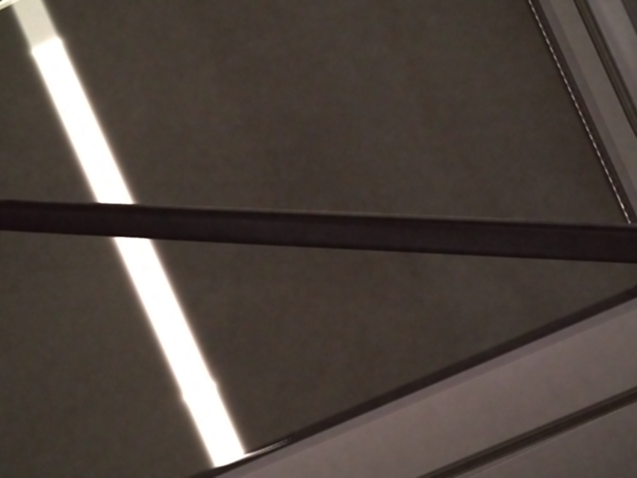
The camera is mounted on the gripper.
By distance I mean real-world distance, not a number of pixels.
**Question:** Between the spot at 517,249 and the spot at 595,227, what's the distance?
**Answer:** 0.013 meters

**Question:** How far away does the spot at 629,59 sit from the point where this was shot?
**Answer:** 0.234 meters

**Question:** Is the spot at 417,249 nearer to the camera than the spot at 609,21, or the other way round?
**Answer:** the spot at 417,249

**Question:** What's the distance between the spot at 417,249 and the spot at 629,59?
**Answer:** 0.126 meters

**Question:** Is the spot at 449,249 more than 0.09 meters from where the picture was taken? Write 1 for yes and 0 for no.
**Answer:** 1

